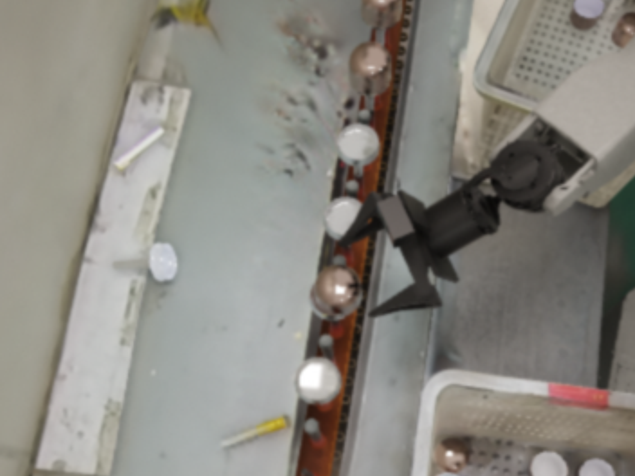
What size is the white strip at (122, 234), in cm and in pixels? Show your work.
True size ≈ 60.0 cm
Edge pixels: (72, 472), (155, 83)
Apparent size = √((155 - 72)² + (472 - 83)²) = 398 px
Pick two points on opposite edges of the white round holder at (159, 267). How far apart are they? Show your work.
True size ≈ 8.7 cm
Edge pixels: (114, 262), (176, 262)
Apparent size = 176 - 114 = 62 px
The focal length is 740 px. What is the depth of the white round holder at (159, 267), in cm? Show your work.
Distance from the camera = focal length × true size / apparent size = 740 × 8.7 / 62 = 103.8 cm
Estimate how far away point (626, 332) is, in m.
1.605
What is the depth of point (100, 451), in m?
1.006
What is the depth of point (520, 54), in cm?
136.0
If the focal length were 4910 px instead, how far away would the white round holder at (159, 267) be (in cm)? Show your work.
Distance from the camera = focal length × true size / apparent size = 4910 × 8.7 / 62 = 689.0 cm
